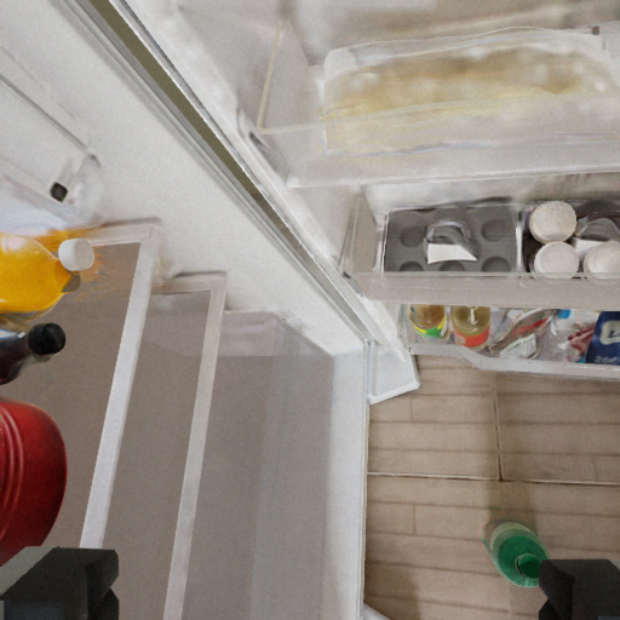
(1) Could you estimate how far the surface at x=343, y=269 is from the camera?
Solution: 54.3 cm
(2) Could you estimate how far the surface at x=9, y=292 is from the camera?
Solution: 46.4 cm
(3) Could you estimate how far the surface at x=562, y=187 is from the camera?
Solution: 53.0 cm
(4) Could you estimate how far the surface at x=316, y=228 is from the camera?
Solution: 46.0 cm
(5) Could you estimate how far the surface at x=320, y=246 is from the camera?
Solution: 48.8 cm
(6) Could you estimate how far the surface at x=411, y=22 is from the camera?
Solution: 35.9 cm
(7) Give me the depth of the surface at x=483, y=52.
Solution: 30.1 cm
